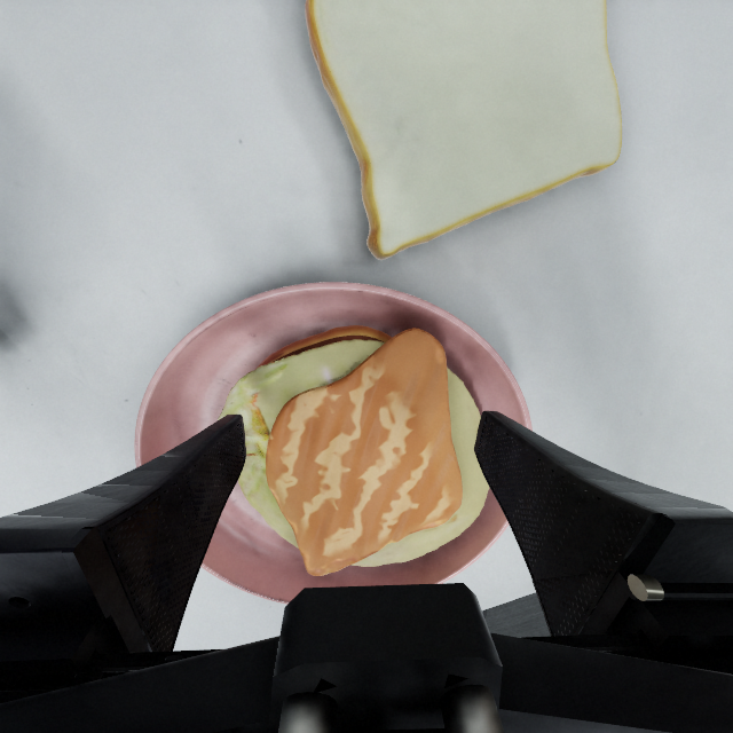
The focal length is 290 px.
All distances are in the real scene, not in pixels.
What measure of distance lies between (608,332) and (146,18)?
265 mm

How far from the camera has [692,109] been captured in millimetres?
135

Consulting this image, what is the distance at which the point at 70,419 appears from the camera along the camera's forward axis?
17.9 cm

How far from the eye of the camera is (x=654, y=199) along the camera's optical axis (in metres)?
0.148

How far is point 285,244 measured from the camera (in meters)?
0.149

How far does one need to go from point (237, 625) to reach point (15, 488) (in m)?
0.196

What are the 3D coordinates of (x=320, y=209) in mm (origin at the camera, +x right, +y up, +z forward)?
(-23, 77, 144)

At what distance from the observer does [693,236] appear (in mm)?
155

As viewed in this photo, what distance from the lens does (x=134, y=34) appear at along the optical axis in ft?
0.392

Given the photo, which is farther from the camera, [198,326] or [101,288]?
[101,288]

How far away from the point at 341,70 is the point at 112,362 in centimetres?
18.3

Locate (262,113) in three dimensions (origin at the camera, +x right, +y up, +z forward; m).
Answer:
(-0.046, 0.112, 0.130)

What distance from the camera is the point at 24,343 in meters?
0.161

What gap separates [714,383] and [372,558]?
24.6 cm

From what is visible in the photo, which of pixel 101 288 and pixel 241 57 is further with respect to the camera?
pixel 101 288

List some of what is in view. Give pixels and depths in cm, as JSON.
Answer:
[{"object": "bacon rasher", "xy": [359, 439], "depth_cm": 15.5}]

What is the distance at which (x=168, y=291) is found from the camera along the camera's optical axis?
155mm

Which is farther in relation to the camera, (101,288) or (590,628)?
(101,288)
